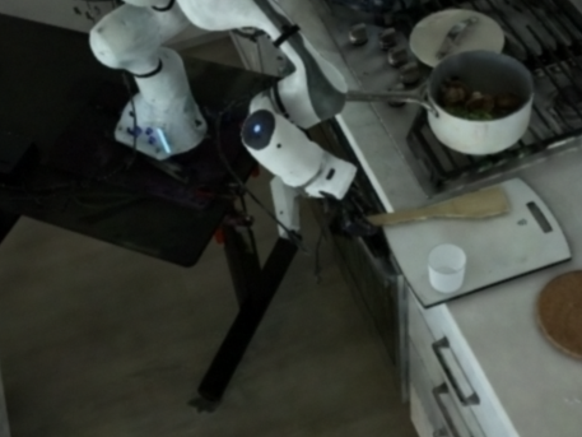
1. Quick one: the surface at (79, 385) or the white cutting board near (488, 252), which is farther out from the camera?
the surface at (79, 385)
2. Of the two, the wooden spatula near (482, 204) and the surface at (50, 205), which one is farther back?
the surface at (50, 205)
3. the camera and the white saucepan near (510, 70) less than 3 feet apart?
no
